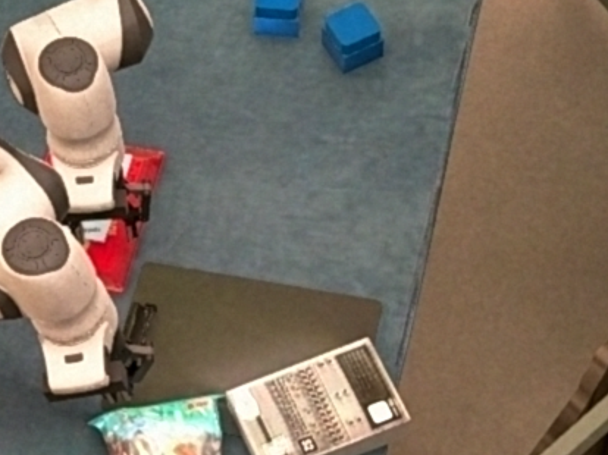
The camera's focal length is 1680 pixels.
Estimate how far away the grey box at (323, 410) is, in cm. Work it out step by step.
True size ≈ 19.1 cm
Edge pixels: (245, 441), (393, 384)
Size in the image = √((393 − 245)² + (441 − 384)²) = 159 px
Distance from the camera = focal length × true size ÷ size in the image = 1680 × 19.1 ÷ 159 = 201.8 cm
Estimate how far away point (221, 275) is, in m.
2.19
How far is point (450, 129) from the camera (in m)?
2.26
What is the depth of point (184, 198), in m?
2.26
